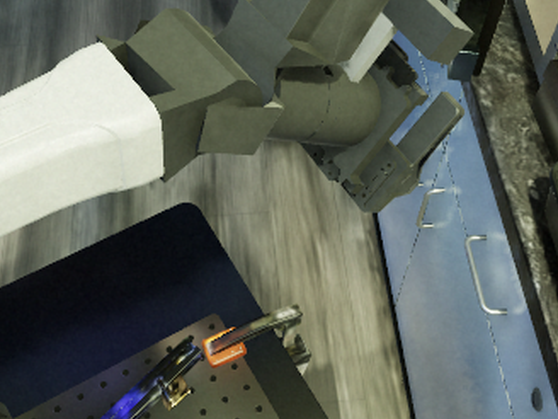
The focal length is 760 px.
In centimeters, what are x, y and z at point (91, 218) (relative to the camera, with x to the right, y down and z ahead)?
(-43.4, 2.2, 175.1)

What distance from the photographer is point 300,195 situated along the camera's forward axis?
1790mm

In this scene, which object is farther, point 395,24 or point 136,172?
point 395,24

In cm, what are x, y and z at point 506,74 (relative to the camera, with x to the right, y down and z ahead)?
(28.1, -16.7, 94.7)

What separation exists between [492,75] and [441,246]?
0.327 m

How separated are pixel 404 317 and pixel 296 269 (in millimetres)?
284

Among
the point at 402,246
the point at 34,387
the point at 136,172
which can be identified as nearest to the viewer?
the point at 136,172

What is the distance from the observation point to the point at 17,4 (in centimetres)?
212.3

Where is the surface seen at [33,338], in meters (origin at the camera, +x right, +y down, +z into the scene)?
(-0.264, 0.138, 0.818)

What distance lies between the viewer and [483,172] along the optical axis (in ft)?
3.140

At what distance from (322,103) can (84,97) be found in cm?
16.0

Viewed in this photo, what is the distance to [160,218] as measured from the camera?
2.946 ft

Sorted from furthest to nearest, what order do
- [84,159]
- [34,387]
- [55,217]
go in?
[55,217] > [34,387] > [84,159]

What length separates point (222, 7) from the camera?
6.954 feet

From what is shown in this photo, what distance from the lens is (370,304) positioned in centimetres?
164.4

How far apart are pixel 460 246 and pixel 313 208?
27.91 inches

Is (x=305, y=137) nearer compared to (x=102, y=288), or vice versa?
(x=305, y=137)

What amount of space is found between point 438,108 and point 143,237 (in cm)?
46.3

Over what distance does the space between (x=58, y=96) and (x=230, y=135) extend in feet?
0.303

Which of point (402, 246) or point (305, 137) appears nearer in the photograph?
point (305, 137)

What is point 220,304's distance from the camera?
0.842 metres

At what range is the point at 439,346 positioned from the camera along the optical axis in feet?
4.079

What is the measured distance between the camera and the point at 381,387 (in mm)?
1547
